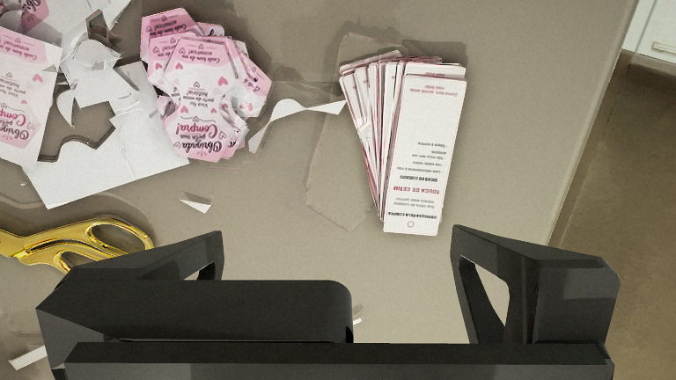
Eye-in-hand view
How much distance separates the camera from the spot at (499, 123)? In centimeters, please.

37.9 centimeters

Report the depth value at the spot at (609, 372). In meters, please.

0.127 meters

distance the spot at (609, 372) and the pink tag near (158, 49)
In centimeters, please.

31.6 centimeters

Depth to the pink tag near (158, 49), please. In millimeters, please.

344 millimeters

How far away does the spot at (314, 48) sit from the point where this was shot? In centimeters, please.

35.7 centimeters

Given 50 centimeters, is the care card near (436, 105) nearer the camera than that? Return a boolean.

True

